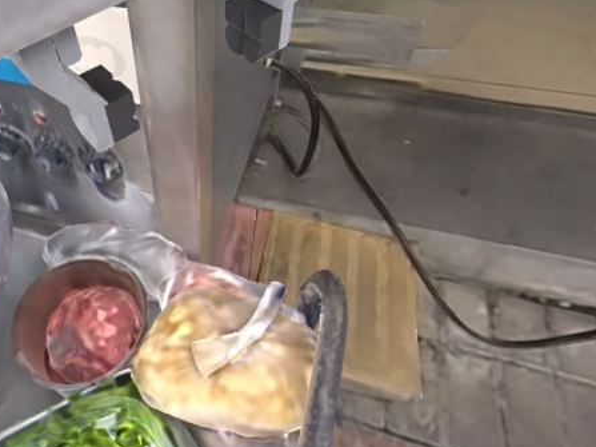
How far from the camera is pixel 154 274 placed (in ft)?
1.232

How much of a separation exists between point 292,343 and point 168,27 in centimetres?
25.2

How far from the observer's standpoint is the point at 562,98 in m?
1.352

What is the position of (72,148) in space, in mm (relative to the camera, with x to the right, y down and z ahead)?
(-274, -90, 456)

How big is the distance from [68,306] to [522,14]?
1.704 meters

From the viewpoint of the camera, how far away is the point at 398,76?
131.8 cm

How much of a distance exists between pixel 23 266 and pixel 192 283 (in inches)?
7.95

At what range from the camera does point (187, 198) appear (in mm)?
458

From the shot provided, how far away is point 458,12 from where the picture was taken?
158.0cm

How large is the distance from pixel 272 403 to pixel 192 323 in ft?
0.255

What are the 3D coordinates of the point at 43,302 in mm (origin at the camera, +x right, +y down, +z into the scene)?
(-237, 74, 349)

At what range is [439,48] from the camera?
4.699 ft

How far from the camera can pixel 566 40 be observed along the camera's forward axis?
153.8 cm

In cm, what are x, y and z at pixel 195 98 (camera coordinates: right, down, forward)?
(-9.3, -10.7, 34.9)

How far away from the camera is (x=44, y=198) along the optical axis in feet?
1.800

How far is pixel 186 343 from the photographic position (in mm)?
313
